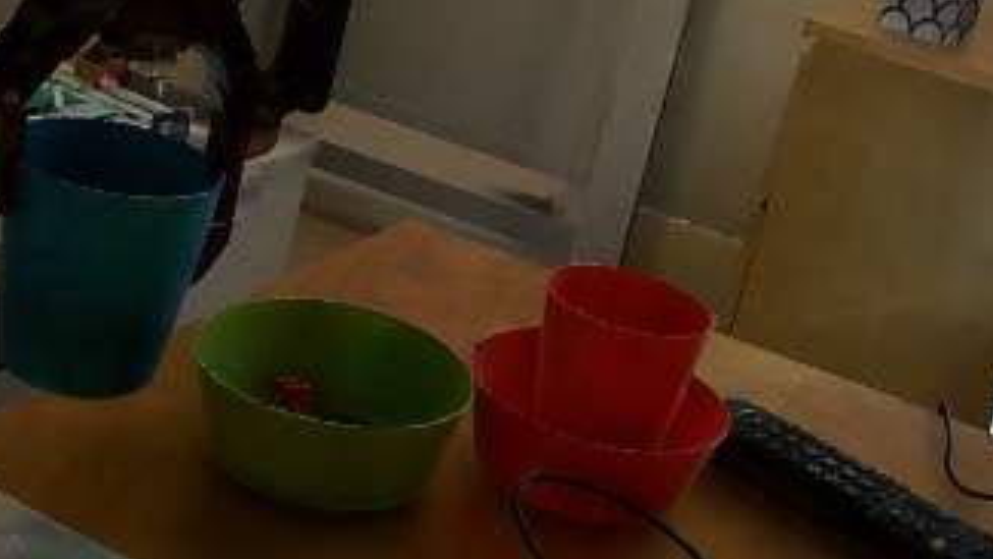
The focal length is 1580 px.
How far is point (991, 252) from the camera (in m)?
2.093
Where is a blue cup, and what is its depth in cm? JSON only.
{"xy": [99, 200], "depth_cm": 52.0}
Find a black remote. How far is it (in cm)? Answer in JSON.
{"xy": [939, 548], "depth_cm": 68.3}
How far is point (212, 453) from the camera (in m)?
0.644
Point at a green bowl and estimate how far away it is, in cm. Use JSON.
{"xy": [365, 413], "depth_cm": 71.3}
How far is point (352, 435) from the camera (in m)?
0.607
